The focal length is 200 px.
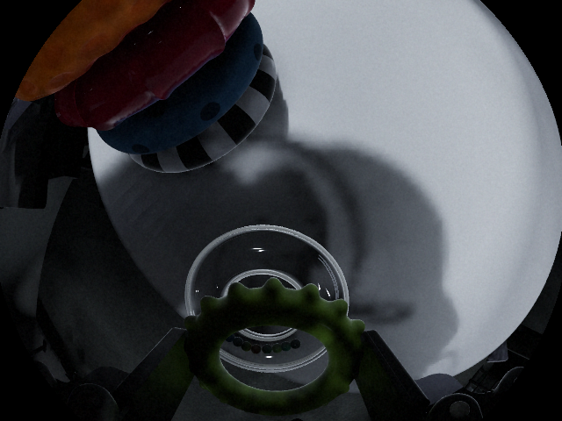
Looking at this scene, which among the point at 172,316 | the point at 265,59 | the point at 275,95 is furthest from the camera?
the point at 172,316

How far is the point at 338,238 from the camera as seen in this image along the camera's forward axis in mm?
103

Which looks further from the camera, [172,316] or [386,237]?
[172,316]

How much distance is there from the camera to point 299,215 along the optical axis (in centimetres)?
10.4

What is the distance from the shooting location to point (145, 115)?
5.6 centimetres

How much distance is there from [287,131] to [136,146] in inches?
3.00

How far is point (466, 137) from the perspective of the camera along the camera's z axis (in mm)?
101

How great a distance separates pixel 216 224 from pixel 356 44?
0.158 meters

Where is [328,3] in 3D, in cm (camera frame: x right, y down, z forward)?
(4.2, -18.0, 10.3)

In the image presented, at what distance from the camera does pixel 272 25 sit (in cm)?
10.4

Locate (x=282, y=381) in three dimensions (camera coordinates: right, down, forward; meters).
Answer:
(0.010, 1.353, 1.177)

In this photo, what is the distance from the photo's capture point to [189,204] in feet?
0.344

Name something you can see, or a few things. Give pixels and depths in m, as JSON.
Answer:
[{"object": "yellow green ring", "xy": [292, 302], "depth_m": 0.049}]

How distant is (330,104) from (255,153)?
0.173 ft

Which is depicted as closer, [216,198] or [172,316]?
[216,198]

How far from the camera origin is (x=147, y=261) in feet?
0.346

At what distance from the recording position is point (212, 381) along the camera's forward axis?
0.048 meters
